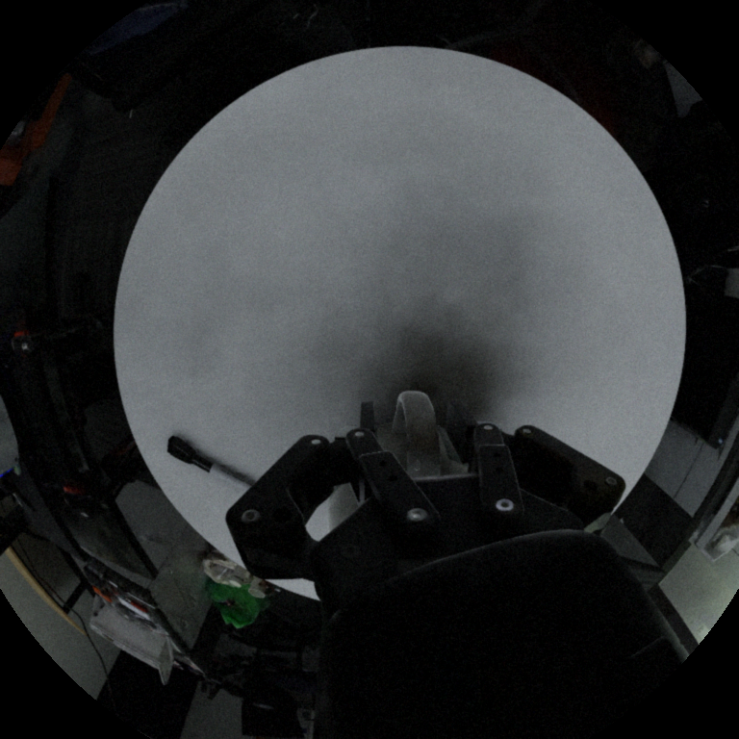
Input: Compute the displacement from the fingertips to the spot at [514, 295] in the end-effector frame. Report lengths in inches. Digits only. Use signs: + is left and up and forward.
Output: -3.1, 2.8, 1.4
Input: How close are the fingertips to the spot at [263, 96], distance-wise in inches? Digits only.
Output: 10.0
Input: Along the viewing direction, how far away is the spot at [406, 337] in inches? Digits only.
Output: 7.8
Input: What's the vertical misalignment between the gripper heading and the spot at [406, 337], seen in the wrist cam in inches? Digits only. Use signs: + is up.
Output: 1.5
